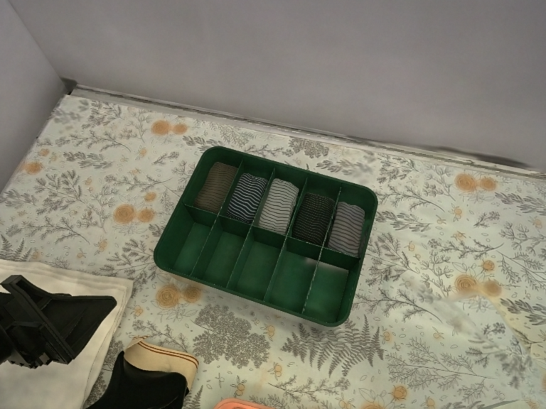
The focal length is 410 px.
Tell me if the surface at 169,146 is beyond 54 centimetres from the camera. Reply YES or NO. YES
Judging from the image, how far is the surface at 247,155 from the surface at 169,146, in centimetres? Around 20.5 centimetres.
For my depth test, please say which of the surface at 323,141 and the surface at 247,155 is the farther object. The surface at 323,141 is more distant.
If you stretched a string from the surface at 137,145 straight to the surface at 402,400, how long would it be, in centimetres? 65.6 centimetres or so.
